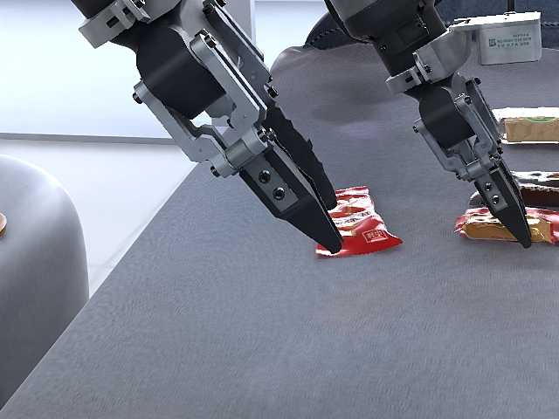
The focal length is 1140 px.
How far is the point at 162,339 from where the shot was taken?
737 millimetres

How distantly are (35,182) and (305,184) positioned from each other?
2.448 feet

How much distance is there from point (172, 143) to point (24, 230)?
1.159 m

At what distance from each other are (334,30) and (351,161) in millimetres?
384

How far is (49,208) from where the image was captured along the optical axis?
1162mm

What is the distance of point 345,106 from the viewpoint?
3.934 ft

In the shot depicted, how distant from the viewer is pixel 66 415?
2.161ft

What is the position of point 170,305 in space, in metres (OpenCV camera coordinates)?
(-0.074, 0.066, 0.782)

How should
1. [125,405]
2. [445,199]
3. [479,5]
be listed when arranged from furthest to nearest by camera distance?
[479,5] → [445,199] → [125,405]

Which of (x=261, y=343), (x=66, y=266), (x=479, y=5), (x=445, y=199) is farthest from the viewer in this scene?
(x=479, y=5)

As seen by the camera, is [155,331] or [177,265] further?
[177,265]

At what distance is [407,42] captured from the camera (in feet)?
2.508

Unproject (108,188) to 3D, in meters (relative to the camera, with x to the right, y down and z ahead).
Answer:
(-0.302, -0.036, 2.020)

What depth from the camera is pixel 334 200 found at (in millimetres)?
571

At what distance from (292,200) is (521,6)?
0.905 m

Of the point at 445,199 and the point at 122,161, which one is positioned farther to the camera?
the point at 122,161

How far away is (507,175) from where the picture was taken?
0.811m

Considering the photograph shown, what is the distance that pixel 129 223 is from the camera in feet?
6.087

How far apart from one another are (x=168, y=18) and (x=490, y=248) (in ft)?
1.402

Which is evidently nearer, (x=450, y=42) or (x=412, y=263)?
(x=450, y=42)

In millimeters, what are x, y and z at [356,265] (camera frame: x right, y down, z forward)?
(56, 41, 826)

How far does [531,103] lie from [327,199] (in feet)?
2.173

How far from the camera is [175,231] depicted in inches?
35.72
